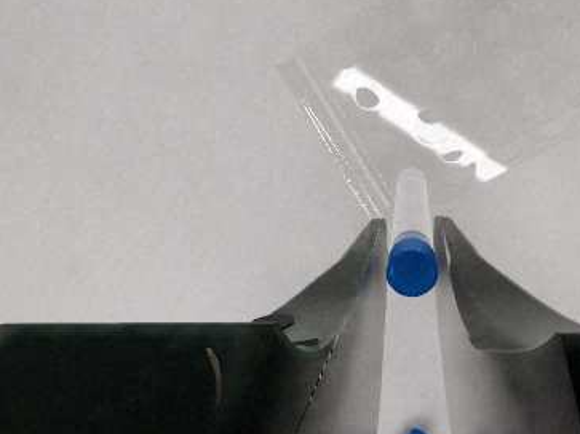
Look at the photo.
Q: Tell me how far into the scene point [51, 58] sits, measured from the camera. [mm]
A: 229mm.
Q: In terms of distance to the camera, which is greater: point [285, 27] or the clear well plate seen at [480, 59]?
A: Point [285, 27].
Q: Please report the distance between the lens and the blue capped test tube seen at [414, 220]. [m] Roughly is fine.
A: 0.14m.
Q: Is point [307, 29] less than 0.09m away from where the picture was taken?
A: No.
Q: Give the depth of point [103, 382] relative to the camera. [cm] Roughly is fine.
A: 4cm.
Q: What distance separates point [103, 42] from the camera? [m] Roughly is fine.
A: 0.22m.
